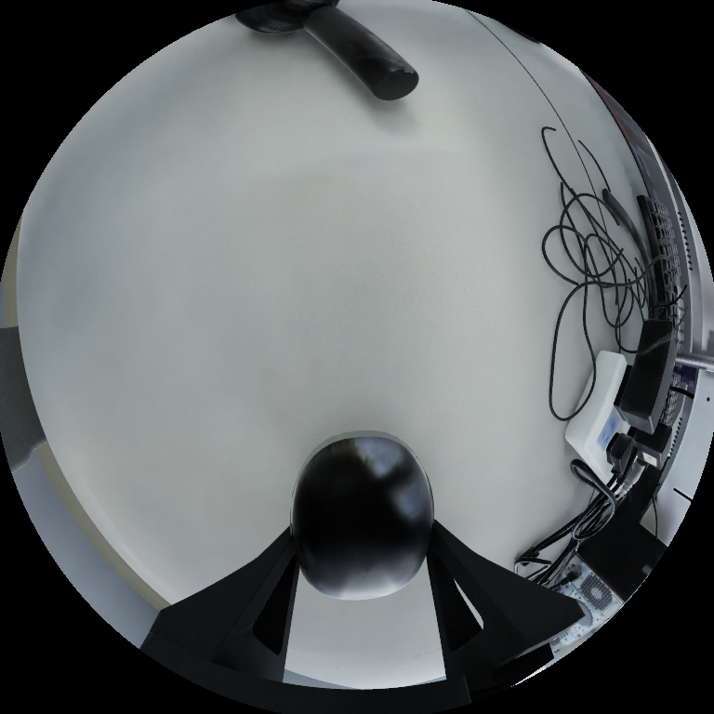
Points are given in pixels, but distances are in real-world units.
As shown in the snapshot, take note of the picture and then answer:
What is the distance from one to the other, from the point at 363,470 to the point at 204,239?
133mm

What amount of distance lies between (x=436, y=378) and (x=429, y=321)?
32 mm

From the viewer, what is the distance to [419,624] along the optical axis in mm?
198

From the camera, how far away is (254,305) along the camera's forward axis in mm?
116

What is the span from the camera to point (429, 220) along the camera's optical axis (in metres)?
0.118

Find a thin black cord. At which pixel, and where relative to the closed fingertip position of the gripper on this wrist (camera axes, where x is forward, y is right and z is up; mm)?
(594, 380), offset (40, 184, 61)

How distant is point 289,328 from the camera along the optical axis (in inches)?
4.72

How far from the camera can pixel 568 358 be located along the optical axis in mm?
144

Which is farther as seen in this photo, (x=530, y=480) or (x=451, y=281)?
(x=530, y=480)

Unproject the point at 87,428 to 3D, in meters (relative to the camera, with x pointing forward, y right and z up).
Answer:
(0.112, -0.216, -0.057)

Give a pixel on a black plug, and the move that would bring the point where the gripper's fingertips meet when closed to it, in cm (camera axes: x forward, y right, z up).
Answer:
(624, 445), offset (2.5, 23.1, 0.2)

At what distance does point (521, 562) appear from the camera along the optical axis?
0.178m

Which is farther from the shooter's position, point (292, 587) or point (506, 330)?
point (506, 330)

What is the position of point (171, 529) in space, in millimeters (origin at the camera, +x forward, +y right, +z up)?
(133, -154, -144)

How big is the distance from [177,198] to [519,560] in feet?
1.448

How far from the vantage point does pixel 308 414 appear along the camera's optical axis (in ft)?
0.420

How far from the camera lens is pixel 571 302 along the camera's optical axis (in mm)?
137

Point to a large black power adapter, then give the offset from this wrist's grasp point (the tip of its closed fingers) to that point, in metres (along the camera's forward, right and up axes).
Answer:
[638,398], offset (0.010, 0.216, 0.047)

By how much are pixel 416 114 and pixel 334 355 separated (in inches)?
6.42

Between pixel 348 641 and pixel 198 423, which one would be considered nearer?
pixel 198 423
